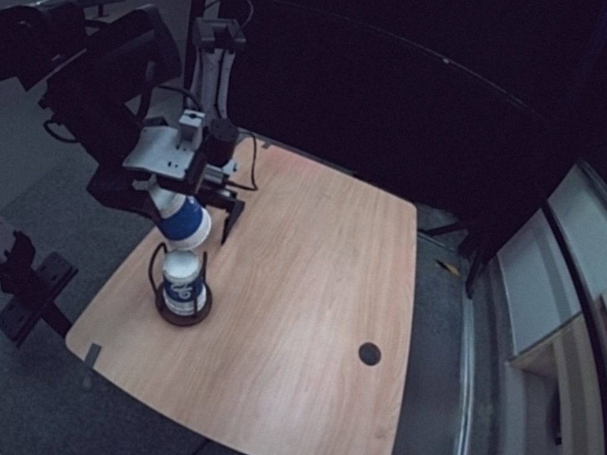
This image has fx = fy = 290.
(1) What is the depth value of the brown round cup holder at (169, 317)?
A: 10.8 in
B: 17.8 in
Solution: B
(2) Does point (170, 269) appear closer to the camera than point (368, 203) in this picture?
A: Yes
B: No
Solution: A
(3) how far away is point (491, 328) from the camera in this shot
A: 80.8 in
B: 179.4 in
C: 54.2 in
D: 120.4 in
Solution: C
